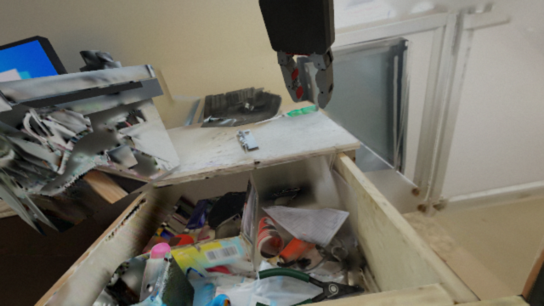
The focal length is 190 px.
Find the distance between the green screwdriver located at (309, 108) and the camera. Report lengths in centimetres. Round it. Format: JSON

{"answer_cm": 58}

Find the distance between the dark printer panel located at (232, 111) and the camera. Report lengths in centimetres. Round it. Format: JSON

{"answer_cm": 77}

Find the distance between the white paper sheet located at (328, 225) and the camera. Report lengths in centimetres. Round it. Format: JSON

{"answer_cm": 36}

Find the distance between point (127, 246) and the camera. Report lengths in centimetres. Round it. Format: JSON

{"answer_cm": 31}

